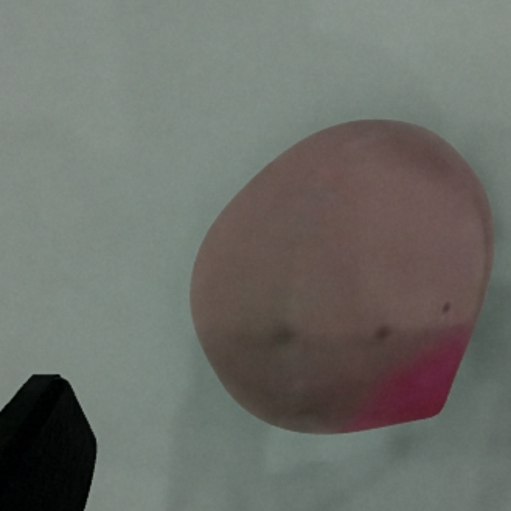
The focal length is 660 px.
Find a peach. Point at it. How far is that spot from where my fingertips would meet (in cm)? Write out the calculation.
Where the fingertips would meet: pixel (339, 408), depth: about 11.8 cm
Peach: pixel (340, 323), depth: about 10.9 cm
Ahead = object depth - fingertip depth = 10.9 - 11.8 = -0.9 cm
Right of the fingertips: about 0.0 cm
Down from the fingertips: about -1.5 cm
Total distance = sqrt(ahead^2 + right^2 + down^2) = sqrt((-0.9)^2 + 0.0^2 + (-1.5)^2) = 1.7 cm
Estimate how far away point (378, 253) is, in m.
0.107
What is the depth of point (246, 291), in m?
0.112
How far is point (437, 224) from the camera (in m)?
0.111
